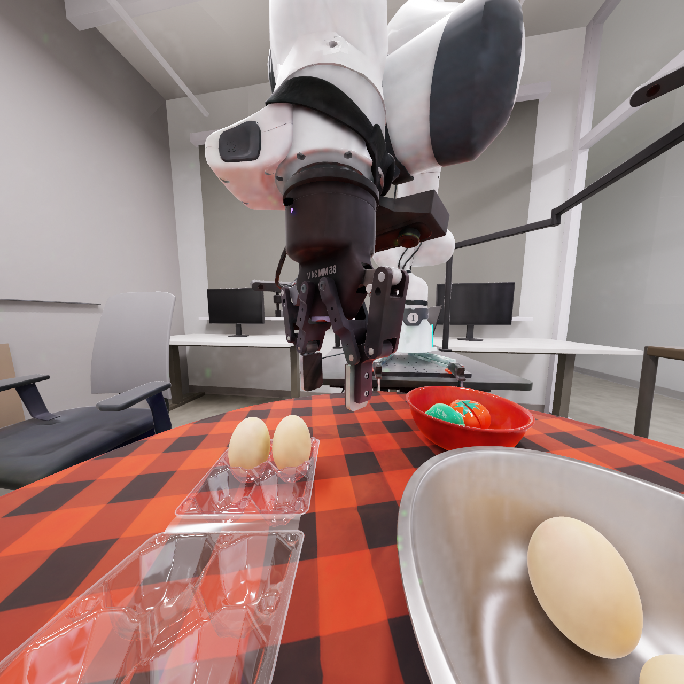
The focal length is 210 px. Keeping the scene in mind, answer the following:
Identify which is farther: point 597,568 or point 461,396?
point 461,396

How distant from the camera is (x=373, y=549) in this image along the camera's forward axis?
0.170m

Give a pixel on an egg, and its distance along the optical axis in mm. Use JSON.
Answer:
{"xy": [287, 450], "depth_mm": 224}

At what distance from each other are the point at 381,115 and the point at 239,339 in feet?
6.459

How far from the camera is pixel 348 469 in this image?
25.9 cm

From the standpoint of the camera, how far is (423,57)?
168mm

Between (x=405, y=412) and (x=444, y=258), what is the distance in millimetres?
508

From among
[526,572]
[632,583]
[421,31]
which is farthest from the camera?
[421,31]

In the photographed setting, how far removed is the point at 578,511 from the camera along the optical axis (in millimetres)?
153

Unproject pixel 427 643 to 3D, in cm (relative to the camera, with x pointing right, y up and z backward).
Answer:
(2.8, -10.0, -7.1)

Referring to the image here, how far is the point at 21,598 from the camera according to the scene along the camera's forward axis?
140 millimetres

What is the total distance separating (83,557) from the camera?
16.4 centimetres

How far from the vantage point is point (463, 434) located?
0.256 m

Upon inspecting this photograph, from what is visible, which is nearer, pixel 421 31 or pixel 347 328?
pixel 347 328

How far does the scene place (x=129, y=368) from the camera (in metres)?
1.109

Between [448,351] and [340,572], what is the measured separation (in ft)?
3.424

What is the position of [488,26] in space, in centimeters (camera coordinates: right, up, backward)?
(9.9, 21.4, -14.6)

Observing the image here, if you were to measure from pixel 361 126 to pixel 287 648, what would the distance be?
0.307 metres
